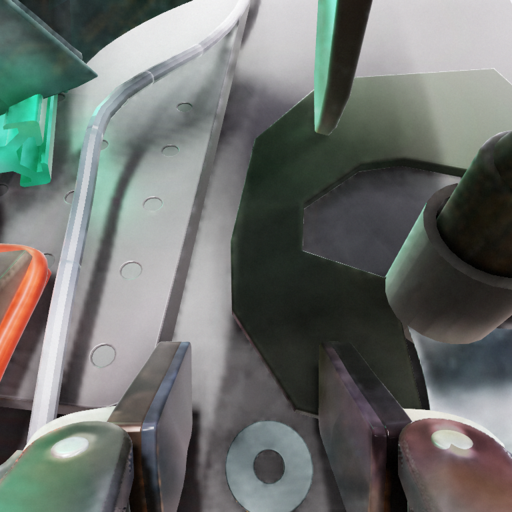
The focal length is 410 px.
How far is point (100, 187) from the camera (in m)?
0.134
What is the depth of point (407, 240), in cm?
10.9
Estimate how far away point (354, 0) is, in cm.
6.5
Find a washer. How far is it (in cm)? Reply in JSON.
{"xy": [241, 469], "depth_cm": 9.6}
